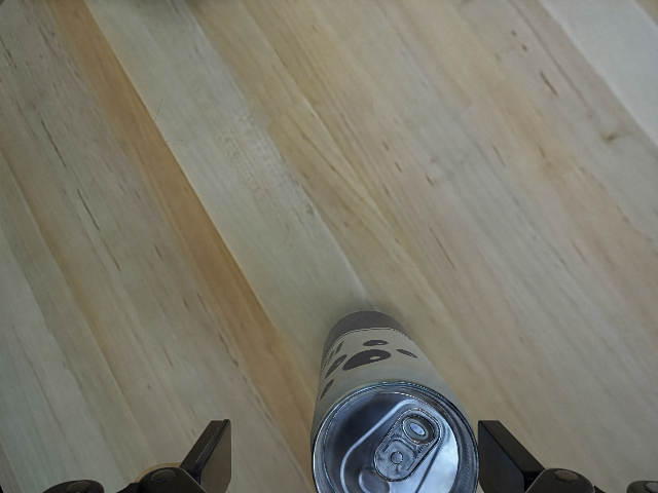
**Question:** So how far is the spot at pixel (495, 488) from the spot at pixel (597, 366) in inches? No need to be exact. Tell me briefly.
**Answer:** About 5 inches apart.

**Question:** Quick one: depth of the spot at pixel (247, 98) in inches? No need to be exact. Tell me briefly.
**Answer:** Looks like 12 inches.

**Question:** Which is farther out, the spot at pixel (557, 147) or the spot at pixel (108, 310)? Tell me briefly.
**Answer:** Farther: the spot at pixel (108, 310)

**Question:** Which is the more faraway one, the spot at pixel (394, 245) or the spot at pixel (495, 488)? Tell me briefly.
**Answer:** the spot at pixel (394, 245)

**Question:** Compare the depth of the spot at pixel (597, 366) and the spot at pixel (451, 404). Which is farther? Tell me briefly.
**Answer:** The farther one is the spot at pixel (597, 366).

